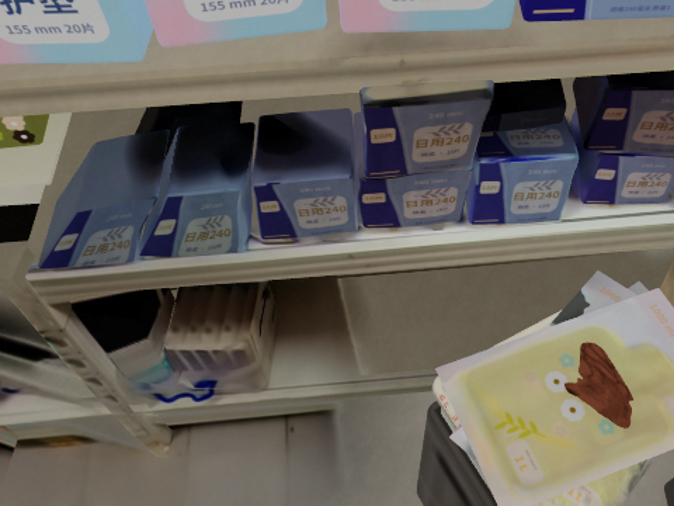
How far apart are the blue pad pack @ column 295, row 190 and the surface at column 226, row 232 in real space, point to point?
~107 mm

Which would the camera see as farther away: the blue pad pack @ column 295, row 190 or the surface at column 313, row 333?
the surface at column 313, row 333

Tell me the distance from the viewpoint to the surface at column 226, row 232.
~788 mm

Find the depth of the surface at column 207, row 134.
~773 mm

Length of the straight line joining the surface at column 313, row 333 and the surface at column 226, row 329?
~228 mm

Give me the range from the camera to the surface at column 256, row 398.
~1161 mm

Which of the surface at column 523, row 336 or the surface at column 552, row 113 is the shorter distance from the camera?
the surface at column 552, row 113

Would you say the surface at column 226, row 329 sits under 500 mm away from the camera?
no

